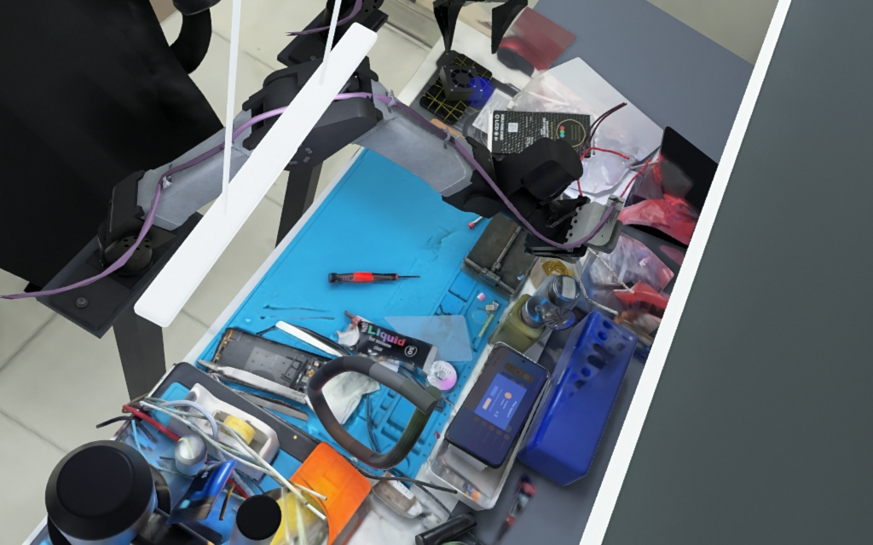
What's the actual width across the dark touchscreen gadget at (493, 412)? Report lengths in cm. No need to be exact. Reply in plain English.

Something like 8 cm.

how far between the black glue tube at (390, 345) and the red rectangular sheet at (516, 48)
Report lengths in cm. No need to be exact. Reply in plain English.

Close to 70 cm.

